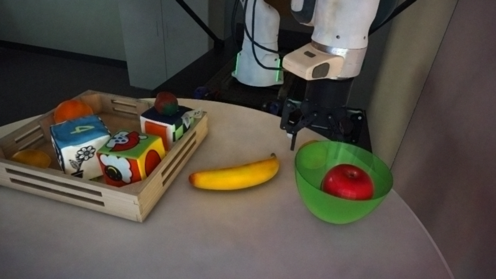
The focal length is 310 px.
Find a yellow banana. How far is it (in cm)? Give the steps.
Pixel: (230, 177)
Endpoints: (195, 186), (278, 165)
Size in the image = sqrt((278 - 195)**2 + (186 - 165)**2) = 86 px
True size ~ 15.8 cm
Distance from the camera = focal length * true size / size in the image = 310 * 15.8 / 86 = 57.0 cm
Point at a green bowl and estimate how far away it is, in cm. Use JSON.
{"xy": [322, 151], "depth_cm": 55.6}
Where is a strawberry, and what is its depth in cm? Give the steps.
Pixel: (168, 105)
Endpoints: (154, 103), (178, 103)
Size in the image = 178 - 154 = 24 px
True size ~ 4.3 cm
Distance from the camera = focal length * true size / size in the image = 310 * 4.3 / 24 = 55.5 cm
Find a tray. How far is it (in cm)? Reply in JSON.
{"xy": [41, 181], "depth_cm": 48.5}
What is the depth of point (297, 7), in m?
0.511
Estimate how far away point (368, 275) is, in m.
0.425
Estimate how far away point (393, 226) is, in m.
0.504
